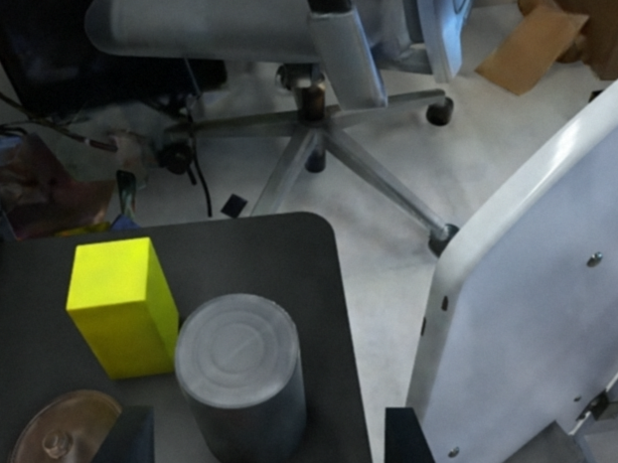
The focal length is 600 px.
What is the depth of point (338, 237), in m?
1.213
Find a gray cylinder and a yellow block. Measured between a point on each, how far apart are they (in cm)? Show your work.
Gray cylinder: at (254, 414), depth: about 19.6 cm
Yellow block: at (128, 299), depth: about 22.3 cm
Difference across the image: about 5.9 cm
Depth difference = 22.3 - 19.6 = 2.7 cm
Straight-line distance = sqrt(difference across the image^2 + depth difference^2) = sqrt(5.9^2 + 2.7^2) = 6.5 cm
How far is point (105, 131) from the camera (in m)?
1.371
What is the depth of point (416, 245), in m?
1.191
